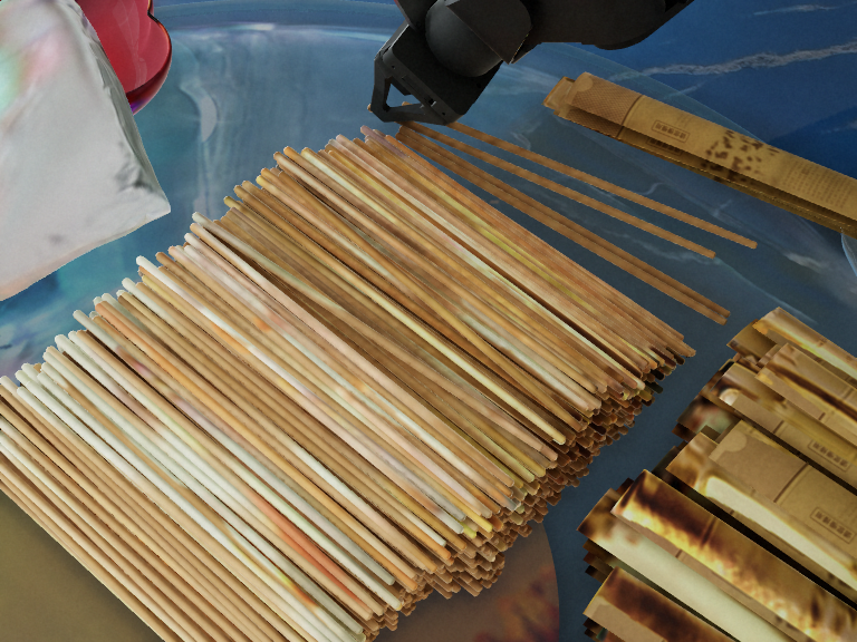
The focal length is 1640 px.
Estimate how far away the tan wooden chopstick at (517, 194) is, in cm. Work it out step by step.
Physical size ~ 27.1 cm
Endpoints: (399, 127), (729, 315)
Apparent size = sqrt((729 - 399)**2 + (315 - 127)**2) = 380 px
Distance from the camera = focal length * physical size / apparent size = 1640 * 27.1 / 380 = 117.0 cm
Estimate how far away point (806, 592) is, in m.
0.884
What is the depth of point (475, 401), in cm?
94.1
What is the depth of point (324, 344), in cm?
96.9
